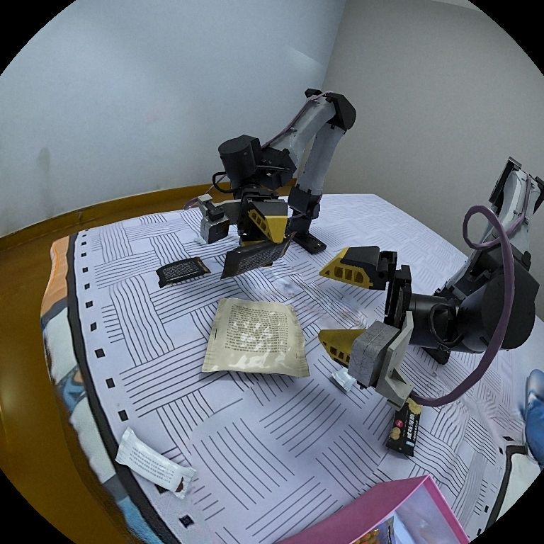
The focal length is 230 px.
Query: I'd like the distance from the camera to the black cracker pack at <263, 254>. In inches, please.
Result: 12.8
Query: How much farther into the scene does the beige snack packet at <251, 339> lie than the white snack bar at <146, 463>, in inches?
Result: 6.5
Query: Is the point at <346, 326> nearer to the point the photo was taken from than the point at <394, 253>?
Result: no
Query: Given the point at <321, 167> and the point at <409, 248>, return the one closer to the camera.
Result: point at <321, 167>
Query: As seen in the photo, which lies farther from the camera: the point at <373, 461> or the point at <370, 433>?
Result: point at <370, 433>
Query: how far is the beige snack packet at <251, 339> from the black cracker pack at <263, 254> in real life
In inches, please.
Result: 5.2
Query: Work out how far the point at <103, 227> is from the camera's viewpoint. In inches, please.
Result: 20.8
